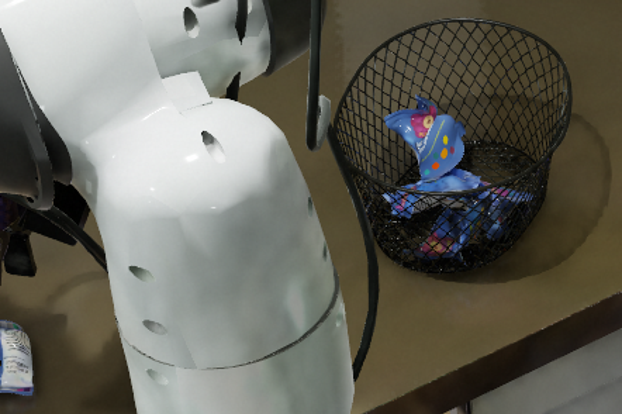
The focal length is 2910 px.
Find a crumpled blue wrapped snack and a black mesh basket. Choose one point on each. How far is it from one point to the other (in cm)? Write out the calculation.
Crumpled blue wrapped snack: at (443, 155), depth ≈ 223.8 cm
Black mesh basket: at (541, 187), depth ≈ 218.5 cm
Gap across the image ≈ 7.6 cm
Depth gap = 223.8 - 218.5 = 5.3 cm
Distance = √(gap across the image² + depth gap²) = √(7.6² + 5.3²) = 9.3 cm
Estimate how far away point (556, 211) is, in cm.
222.3
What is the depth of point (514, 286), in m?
2.17
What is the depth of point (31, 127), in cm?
137.2
